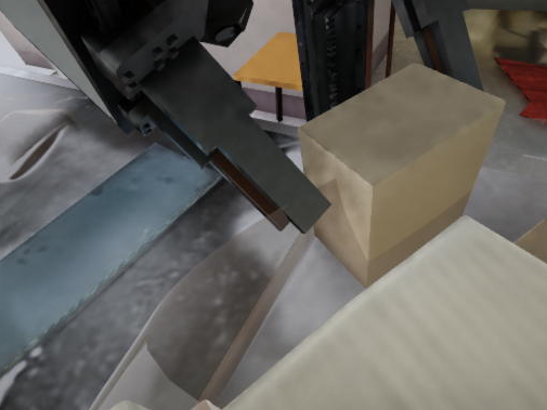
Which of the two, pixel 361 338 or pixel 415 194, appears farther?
pixel 415 194

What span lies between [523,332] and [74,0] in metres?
0.127

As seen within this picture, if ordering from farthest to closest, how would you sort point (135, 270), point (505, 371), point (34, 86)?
point (34, 86)
point (135, 270)
point (505, 371)

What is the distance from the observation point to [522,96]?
1451 millimetres

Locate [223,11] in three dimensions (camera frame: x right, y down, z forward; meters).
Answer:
(-0.020, -0.077, 0.138)

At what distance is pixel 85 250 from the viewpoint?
20.6 cm

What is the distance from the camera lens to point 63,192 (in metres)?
0.250

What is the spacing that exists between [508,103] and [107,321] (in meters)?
1.720

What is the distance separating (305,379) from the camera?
0.233 feet

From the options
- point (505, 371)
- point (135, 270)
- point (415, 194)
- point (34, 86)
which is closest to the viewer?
point (505, 371)

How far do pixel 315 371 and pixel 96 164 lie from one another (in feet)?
0.815

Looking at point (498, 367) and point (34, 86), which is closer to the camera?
point (498, 367)

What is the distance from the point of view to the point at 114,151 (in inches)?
10.69

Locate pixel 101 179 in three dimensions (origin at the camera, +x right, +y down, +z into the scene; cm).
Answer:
(-12.5, -1.9, 25.2)

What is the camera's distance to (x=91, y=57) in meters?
0.113

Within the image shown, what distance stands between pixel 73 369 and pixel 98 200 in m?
0.109

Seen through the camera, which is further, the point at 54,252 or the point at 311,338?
the point at 54,252

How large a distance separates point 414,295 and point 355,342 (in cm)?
1.7

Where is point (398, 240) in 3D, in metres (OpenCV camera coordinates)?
(0.060, 0.017, 0.167)

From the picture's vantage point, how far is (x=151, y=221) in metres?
0.212

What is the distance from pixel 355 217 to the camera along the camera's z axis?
0.150m

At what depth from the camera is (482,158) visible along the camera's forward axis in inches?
6.41

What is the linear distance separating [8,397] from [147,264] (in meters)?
0.083
